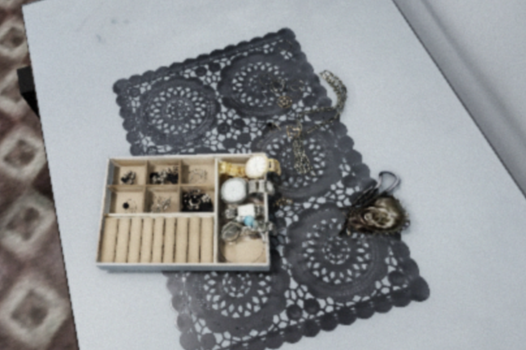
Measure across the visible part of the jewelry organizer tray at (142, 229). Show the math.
True size ≈ 16.0 cm
Edge pixels: (182, 154), (182, 270)
Size in the image = 270 - 154 = 116 px
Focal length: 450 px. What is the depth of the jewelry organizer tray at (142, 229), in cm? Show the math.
Distance from the camera = focal length · true size / size in the image = 450 · 16.0 / 116 = 62.1 cm
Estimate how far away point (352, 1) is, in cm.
73.9
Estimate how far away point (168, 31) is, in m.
0.76
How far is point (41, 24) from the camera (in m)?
0.80
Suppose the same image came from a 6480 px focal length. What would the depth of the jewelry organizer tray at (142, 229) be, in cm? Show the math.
Distance from the camera = focal length · true size / size in the image = 6480 · 16.0 / 116 = 893.8 cm
